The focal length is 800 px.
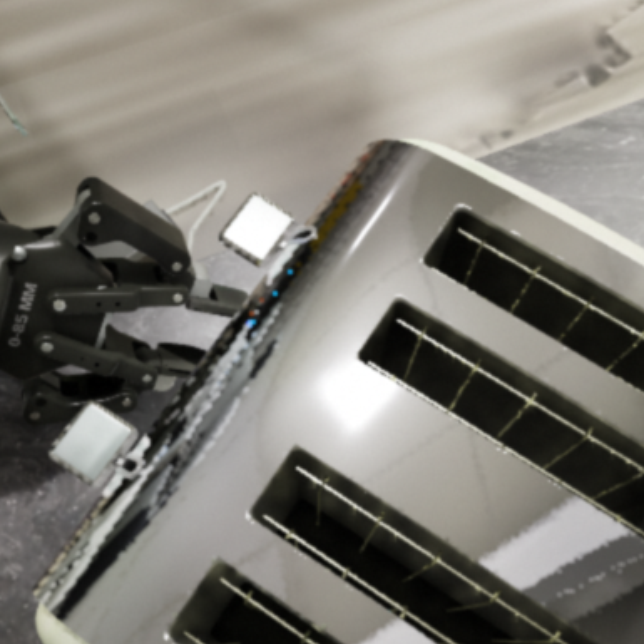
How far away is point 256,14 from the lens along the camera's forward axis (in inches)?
64.14

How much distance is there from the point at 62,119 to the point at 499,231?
1.369 meters

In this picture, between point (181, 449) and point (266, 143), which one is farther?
point (266, 143)

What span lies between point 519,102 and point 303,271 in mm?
1350

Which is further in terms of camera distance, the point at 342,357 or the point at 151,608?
the point at 342,357

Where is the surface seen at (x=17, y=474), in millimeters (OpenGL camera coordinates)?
(-178, -89, -467)

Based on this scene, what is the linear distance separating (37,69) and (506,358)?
58.85 inches

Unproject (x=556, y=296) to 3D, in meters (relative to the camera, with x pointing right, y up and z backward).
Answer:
(0.101, 0.011, -0.347)

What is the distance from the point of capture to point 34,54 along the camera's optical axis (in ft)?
5.207

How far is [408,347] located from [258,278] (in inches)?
7.13

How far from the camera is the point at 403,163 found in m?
0.345

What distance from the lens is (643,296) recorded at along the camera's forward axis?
319mm

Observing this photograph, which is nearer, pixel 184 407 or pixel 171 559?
pixel 171 559

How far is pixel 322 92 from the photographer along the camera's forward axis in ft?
5.126

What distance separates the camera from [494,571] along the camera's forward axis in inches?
11.00

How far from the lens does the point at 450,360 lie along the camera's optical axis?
1.116 feet

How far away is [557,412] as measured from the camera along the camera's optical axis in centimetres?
31.9

